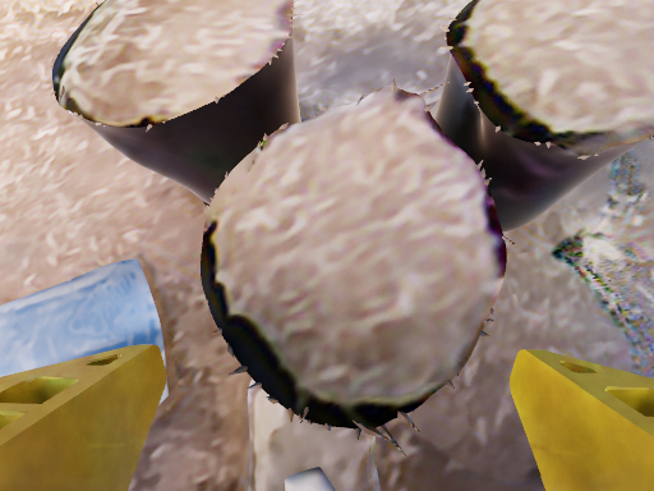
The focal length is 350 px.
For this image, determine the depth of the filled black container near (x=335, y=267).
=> Depth: 4.1in.
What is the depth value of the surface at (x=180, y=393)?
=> The surface at (x=180, y=393) sits about 7.9in away.
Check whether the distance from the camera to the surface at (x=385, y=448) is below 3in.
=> Nope
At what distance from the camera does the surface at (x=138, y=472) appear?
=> 7.4in or so.
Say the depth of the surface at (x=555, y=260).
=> Its depth is about 8.7in.
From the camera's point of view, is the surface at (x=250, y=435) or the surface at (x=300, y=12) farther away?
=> I'd go with the surface at (x=300, y=12).
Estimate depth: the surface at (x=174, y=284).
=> Roughly 8.5in.
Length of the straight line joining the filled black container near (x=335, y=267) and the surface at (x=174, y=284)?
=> Best guess: 5.9in.
